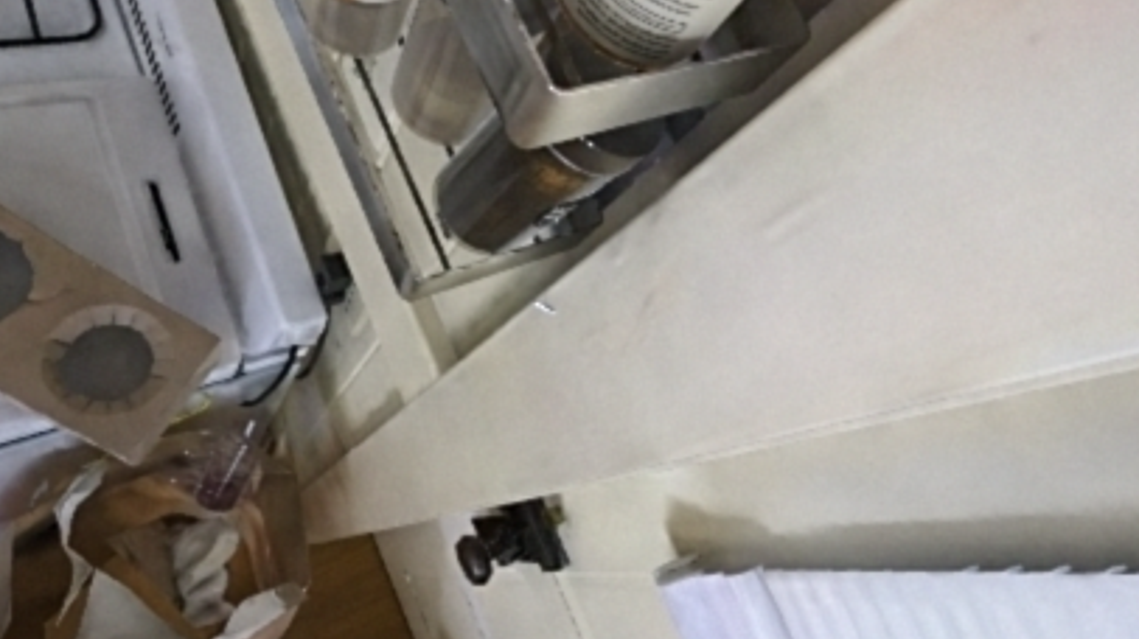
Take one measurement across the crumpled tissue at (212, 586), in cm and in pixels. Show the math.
True size ≈ 10.3 cm
Opposite edges: (200, 521), (220, 622)
Apparent size = √((220 − 200)² + (622 − 521)²) = 103 px
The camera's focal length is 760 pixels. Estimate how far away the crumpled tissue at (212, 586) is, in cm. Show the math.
Depth = focal length × true size ÷ apparent size = 760 × 10.3 ÷ 103 = 76.0 cm
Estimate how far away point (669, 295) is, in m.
0.26
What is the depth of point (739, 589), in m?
0.47
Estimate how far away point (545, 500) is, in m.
0.75
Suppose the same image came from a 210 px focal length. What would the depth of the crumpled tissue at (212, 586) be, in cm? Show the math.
Depth = focal length × true size ÷ apparent size = 210 × 10.3 ÷ 103 = 21.0 cm
